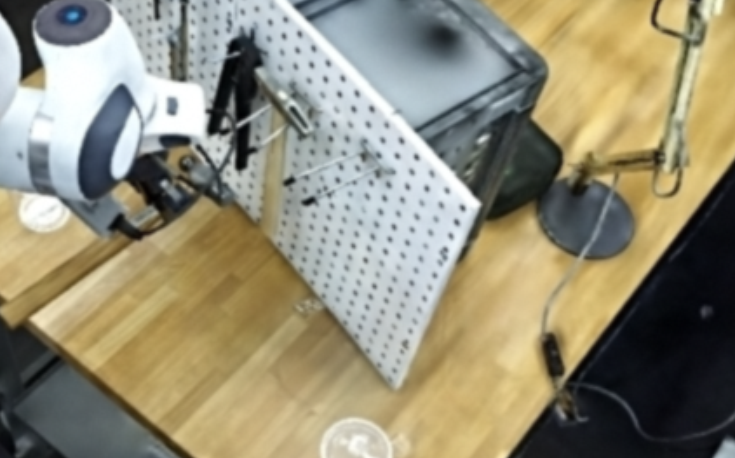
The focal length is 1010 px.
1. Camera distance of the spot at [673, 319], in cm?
About 238 cm.
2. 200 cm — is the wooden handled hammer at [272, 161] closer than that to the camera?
Yes
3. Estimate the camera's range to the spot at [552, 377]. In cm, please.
Roughly 137 cm.
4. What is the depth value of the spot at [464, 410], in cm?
133 cm, roughly.
